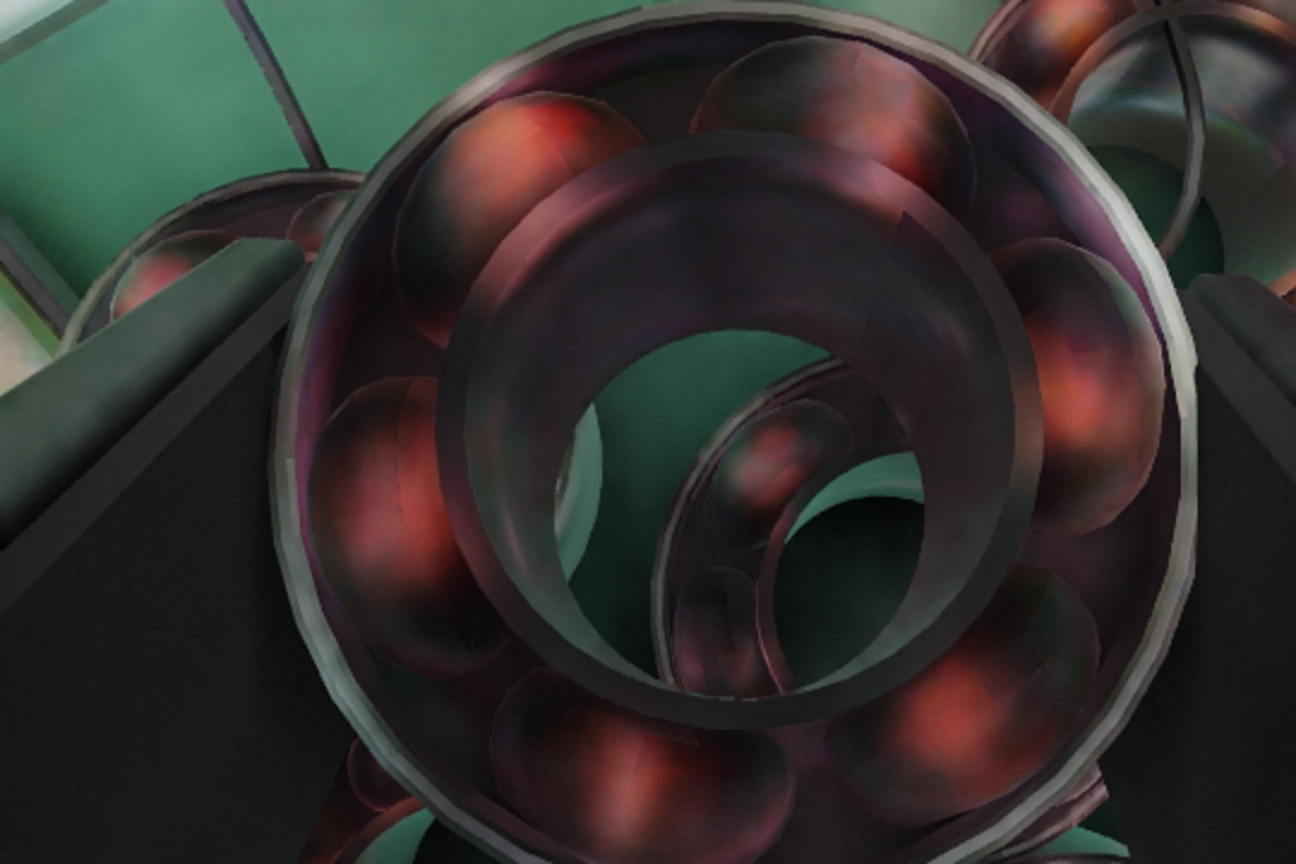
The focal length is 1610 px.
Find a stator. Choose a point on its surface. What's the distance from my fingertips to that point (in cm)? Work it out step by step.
Where the fingertips would meet: at (739, 502), depth ≈ 9.5 cm
Stator: at (1014, 433), depth ≈ 7.2 cm
Ahead = object depth - fingertip depth = 7.2 - 9.5 = -2.3 cm
Right of the fingertips ≈ 1.3 cm
Down from the fingertips ≈ -0.4 cm
Distance = sqrt(ahead^2 + right^2 + down^2) = sqrt((-2.3)^2 + 1.3^2 + (-0.4)^2) = 2.7 cm
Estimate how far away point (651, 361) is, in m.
0.17
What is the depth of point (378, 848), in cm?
13.5
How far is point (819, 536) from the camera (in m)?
0.17
